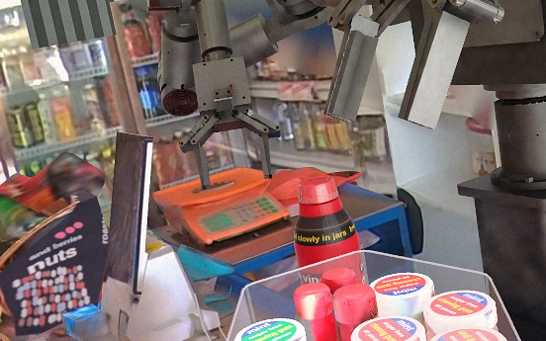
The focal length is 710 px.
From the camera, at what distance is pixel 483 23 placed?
91.4 cm

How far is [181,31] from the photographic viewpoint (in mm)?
1195

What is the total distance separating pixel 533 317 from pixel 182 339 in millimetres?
555

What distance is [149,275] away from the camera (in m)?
1.163

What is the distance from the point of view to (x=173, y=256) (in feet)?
3.860

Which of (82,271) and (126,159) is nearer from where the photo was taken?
(126,159)

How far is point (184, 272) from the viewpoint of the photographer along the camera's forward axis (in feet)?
3.937

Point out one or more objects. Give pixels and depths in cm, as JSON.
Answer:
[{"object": "orange scales", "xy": [225, 205], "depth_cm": 187.0}, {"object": "small blue box", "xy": [80, 321], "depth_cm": 124.7}]

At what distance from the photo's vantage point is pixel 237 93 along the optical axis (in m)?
1.093

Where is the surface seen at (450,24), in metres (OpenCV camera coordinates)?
(0.103, -0.085, 0.409)

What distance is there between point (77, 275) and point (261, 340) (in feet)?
3.197

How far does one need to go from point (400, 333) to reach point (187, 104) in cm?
92.3

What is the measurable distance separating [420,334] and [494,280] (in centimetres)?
60.0

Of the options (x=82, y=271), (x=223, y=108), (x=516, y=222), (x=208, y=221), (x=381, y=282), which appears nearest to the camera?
(x=381, y=282)

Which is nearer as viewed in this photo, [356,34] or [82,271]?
[356,34]

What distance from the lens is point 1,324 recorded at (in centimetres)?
129.6

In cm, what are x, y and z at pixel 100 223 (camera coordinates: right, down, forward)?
(-35.0, 10.8, 144.9)

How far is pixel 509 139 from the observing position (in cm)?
96.9
